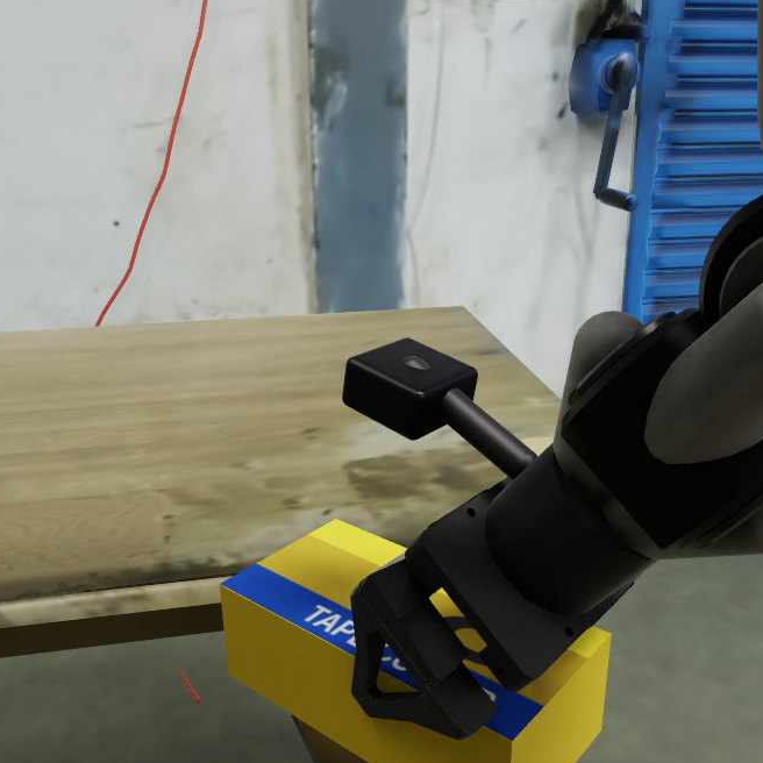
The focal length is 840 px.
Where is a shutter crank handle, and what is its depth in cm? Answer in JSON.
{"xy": [592, 91], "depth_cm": 169.3}
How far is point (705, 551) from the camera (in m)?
0.256
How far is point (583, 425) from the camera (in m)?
0.237
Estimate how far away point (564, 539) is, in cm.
28.9
